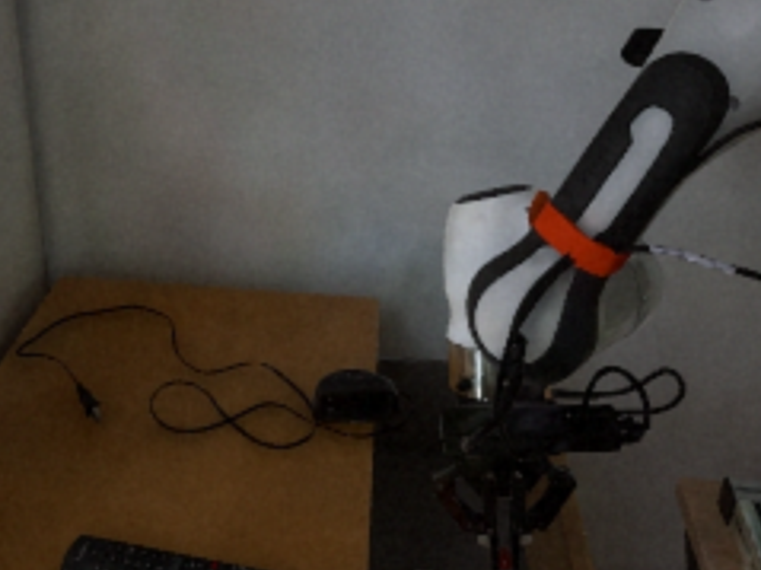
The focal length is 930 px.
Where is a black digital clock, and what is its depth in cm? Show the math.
Pixel: (351, 406)
Endpoints: (312, 396), (398, 396)
Size in pixels = 398 − 312 = 86 px
Actual size ≈ 10.0 cm
Distance from the camera = focal length × actual size ÷ size in pixels = 930 × 10.0 ÷ 86 = 108.1 cm
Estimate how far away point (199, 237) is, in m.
1.42
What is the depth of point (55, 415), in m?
1.09
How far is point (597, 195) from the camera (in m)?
0.62
